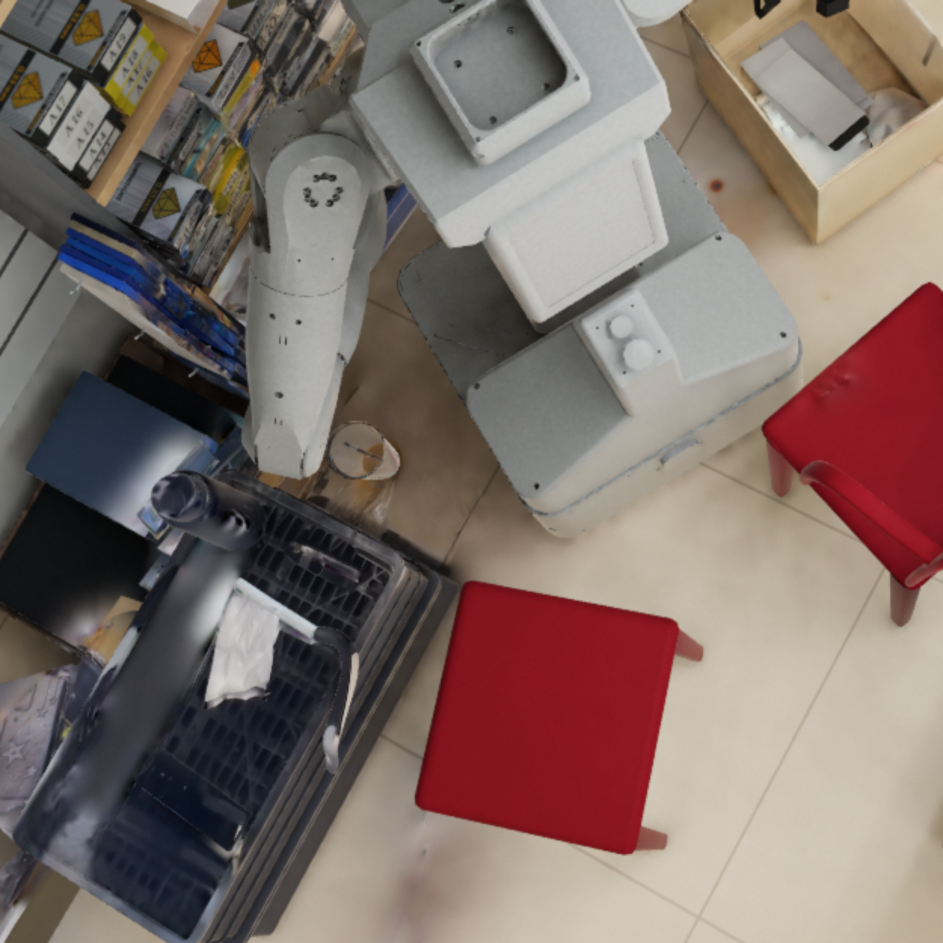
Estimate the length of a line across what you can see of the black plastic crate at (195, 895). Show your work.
Actual span ≈ 65.1 cm
Edges: (123, 914), (348, 523)
Span in the image = sqrt((348 - 123)^2 + (914 - 523)^2) = 451 px
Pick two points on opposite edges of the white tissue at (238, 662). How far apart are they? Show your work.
Actual span ≈ 16.5 cm
Edges: (217, 696), (278, 602)
Span in the image = sqrt((278 - 217)^2 + (696 - 602)^2) = 112 px
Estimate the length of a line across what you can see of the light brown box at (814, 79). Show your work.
Actual span ≈ 36.7 cm
Edges: (736, 137), (914, 7)
Span in the image = sqrt((914 - 736)^2 + (137 - 7)^2) = 220 px
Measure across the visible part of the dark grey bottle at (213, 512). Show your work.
Actual span ≈ 8.6 cm
Edges: (202, 540), (226, 484)
Span in the image = sqrt((226 - 202)^2 + (540 - 484)^2) = 61 px
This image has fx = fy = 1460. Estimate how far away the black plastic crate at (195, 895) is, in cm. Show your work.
Distance from the camera = focal length * actual span / span in the image = 1460 * 65.1 / 451 = 210.7 cm
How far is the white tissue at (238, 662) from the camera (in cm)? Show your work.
Distance from the camera = focal length * actual span / span in the image = 1460 * 16.5 / 112 = 215.1 cm
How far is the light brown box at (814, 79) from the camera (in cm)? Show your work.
Distance from the camera = focal length * actual span / span in the image = 1460 * 36.7 / 220 = 243.6 cm
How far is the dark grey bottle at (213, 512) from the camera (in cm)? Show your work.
Distance from the camera = focal length * actual span / span in the image = 1460 * 8.6 / 61 = 205.8 cm
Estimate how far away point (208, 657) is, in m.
2.18
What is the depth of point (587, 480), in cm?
218.9
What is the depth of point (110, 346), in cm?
257.9
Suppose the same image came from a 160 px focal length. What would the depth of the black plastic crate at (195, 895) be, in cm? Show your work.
Distance from the camera = focal length * actual span / span in the image = 160 * 65.1 / 451 = 23.1 cm
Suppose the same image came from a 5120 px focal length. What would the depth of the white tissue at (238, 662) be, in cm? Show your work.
Distance from the camera = focal length * actual span / span in the image = 5120 * 16.5 / 112 = 754.3 cm
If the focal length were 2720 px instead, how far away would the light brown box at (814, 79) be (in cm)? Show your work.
Distance from the camera = focal length * actual span / span in the image = 2720 * 36.7 / 220 = 453.7 cm
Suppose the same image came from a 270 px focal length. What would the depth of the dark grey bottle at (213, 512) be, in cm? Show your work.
Distance from the camera = focal length * actual span / span in the image = 270 * 8.6 / 61 = 38.1 cm
